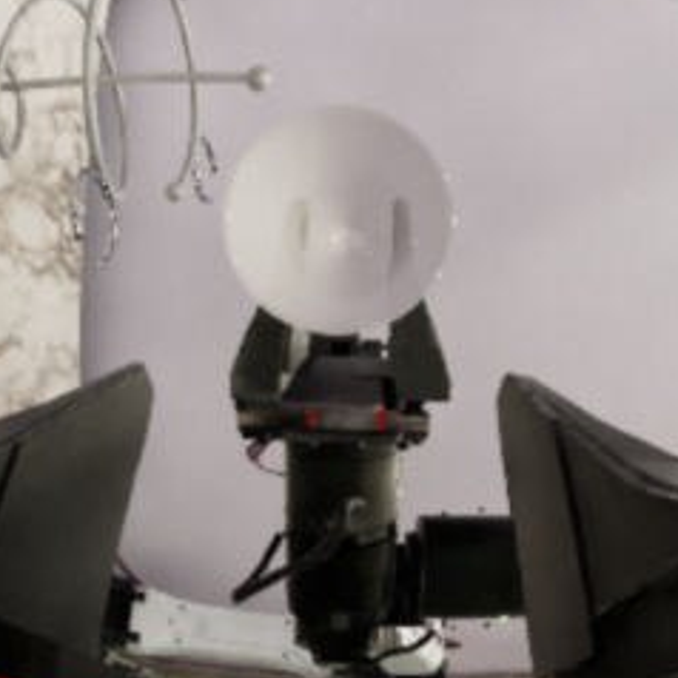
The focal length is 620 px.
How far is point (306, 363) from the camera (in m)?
0.36
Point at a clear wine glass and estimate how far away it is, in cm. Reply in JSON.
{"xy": [377, 226], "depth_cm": 24.1}
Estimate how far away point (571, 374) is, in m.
0.82
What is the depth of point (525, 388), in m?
0.13
